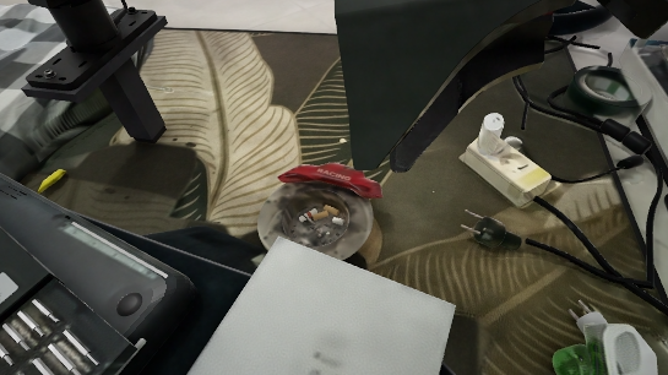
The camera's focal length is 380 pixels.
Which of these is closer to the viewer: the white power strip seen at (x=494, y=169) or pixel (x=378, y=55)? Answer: pixel (x=378, y=55)
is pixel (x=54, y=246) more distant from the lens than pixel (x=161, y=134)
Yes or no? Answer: no
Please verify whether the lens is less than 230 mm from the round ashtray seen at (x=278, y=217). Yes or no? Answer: no
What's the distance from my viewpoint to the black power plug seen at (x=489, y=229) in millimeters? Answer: 446 mm
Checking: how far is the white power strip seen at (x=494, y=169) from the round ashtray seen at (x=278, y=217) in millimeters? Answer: 299 mm
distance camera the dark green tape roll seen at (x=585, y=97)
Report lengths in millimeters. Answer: 591 mm
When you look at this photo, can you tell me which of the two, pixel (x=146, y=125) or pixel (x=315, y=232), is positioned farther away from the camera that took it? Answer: pixel (x=146, y=125)
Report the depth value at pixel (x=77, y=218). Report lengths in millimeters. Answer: 266 mm
